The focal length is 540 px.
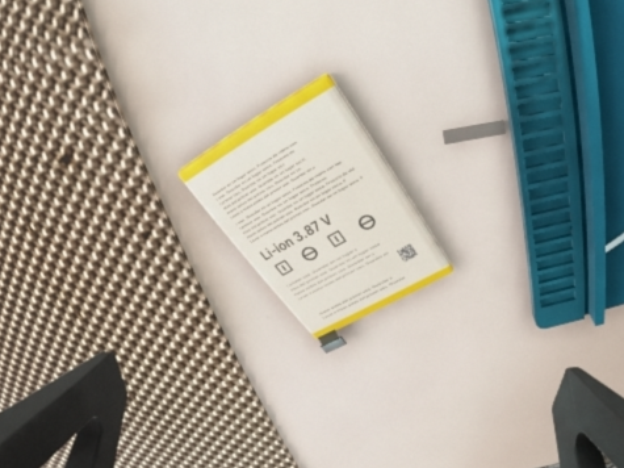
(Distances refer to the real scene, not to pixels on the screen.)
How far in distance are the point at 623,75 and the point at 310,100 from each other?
4.25 inches

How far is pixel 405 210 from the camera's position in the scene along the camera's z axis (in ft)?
0.619

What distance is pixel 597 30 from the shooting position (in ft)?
0.494

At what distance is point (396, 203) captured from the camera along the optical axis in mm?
187

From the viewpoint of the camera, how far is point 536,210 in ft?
0.608

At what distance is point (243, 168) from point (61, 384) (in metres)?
0.108

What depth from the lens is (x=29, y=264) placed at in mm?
217

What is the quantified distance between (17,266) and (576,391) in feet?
0.731

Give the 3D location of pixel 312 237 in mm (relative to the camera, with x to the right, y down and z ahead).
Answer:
(0, 1, 197)

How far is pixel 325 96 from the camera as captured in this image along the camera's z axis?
170 millimetres

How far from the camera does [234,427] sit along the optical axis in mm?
258

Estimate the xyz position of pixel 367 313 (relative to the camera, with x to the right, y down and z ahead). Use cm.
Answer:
(2.2, 3.2, 21.3)

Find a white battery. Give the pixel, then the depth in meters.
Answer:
[342, 192], 0.187 meters

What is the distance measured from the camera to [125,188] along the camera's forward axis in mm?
195
